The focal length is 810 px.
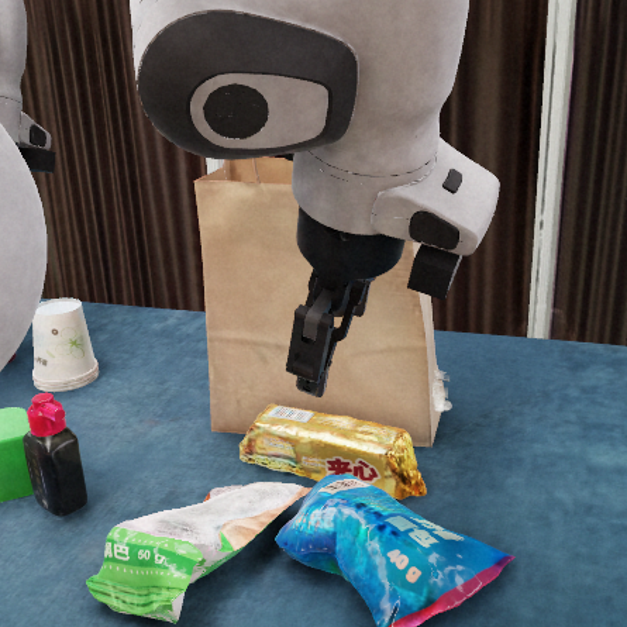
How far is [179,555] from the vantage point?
57.3 cm

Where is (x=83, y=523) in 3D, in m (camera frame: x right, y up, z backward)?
(-0.195, -0.178, -0.695)

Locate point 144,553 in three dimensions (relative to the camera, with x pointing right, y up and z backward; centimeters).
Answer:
(-11.9, -16.9, -57.4)

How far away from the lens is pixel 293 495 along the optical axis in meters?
0.674

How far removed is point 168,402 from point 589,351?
1.645 ft

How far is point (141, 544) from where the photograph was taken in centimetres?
57.9

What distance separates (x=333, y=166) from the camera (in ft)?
1.539

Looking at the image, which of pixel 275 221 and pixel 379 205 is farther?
pixel 275 221

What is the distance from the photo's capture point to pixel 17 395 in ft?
3.036

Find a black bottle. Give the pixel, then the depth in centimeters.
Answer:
(47, 460), 67.9 centimeters

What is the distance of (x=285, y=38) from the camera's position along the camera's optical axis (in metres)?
0.392

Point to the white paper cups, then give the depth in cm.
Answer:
(61, 320), 91.1 cm

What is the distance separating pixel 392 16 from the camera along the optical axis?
396 millimetres

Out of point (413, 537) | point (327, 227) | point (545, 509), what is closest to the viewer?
point (327, 227)

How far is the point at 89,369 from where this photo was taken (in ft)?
3.099

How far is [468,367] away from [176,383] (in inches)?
13.34

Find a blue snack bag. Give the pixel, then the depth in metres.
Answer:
[390,574], 0.572 metres

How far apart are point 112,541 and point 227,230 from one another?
11.77 inches

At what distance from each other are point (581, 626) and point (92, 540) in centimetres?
38.7

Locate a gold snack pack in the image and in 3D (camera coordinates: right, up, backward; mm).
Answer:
[386, 462], at (63, -129, -696)

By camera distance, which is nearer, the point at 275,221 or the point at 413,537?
the point at 413,537
